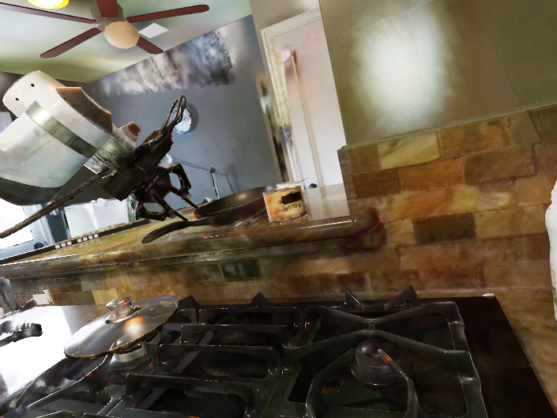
Would pixel (325, 133) be more than 1000 millimetres from the camera in this shot? yep
camera to pixel (359, 199) distance pls
[mm] 580
At what distance from the camera does the black stove grate at (139, 385) appear? [mm] 443
The dark pan at (246, 200) — depth? [mm] 848
Quick one: depth of pixel (143, 187)? [mm] 626
